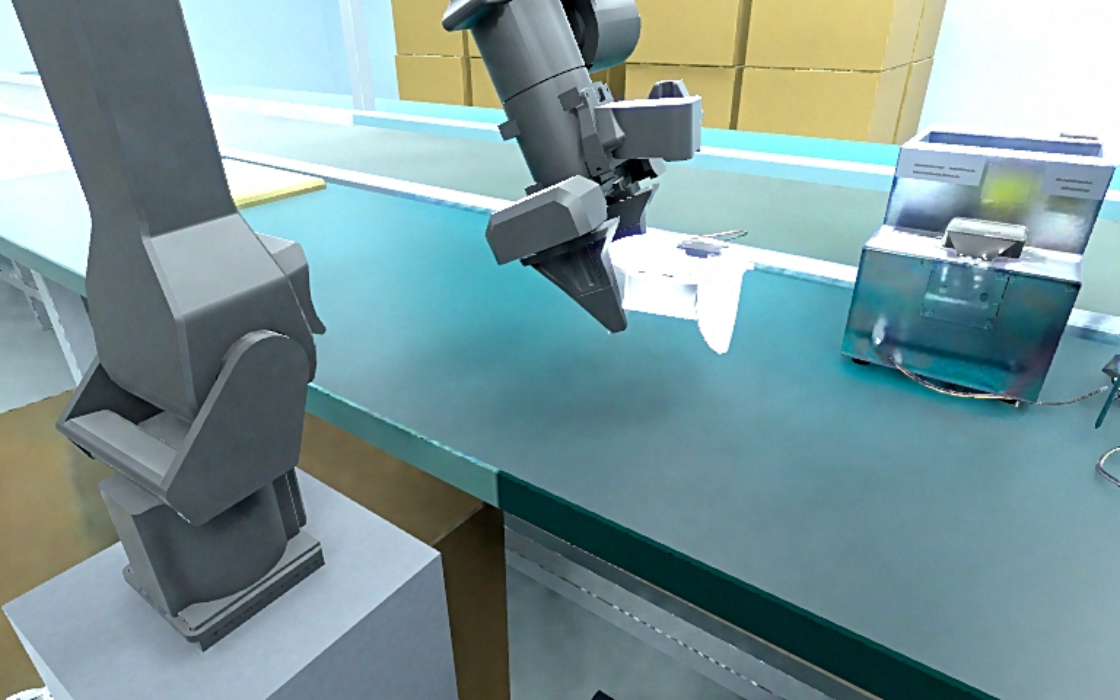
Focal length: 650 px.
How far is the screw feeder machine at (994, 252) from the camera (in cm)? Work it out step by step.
True size ≈ 13.3 cm
Opposite edges: (883, 220), (1082, 278)
Size in pixels = √((1082 − 883)² + (278 − 220)²) = 207 px
Depth = focal length × true size / size in pixels = 650 × 13.3 / 207 = 41.8 cm
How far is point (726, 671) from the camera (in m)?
0.892
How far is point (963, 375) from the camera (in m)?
0.443
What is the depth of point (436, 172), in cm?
109.4
